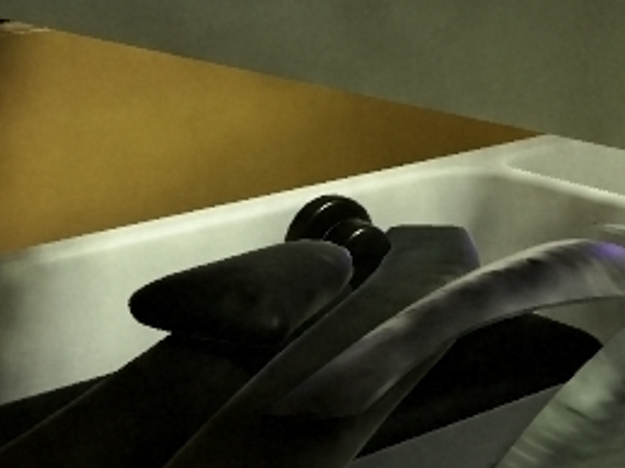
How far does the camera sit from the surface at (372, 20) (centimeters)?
about 12.5 cm
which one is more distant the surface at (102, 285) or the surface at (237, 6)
the surface at (102, 285)
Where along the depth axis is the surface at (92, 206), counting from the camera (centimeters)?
about 29.3 cm
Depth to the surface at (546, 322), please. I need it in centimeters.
about 25.8 cm
